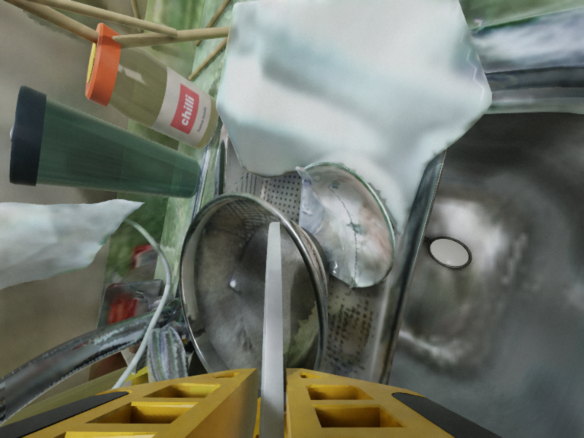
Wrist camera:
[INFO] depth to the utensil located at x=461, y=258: 245 mm
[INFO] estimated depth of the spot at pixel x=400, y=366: 246 mm
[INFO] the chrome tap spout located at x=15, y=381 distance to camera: 154 mm
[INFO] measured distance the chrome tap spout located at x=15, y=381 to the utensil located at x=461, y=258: 431 mm
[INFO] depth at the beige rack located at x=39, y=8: 150 mm
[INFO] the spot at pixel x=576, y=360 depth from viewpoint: 142 mm
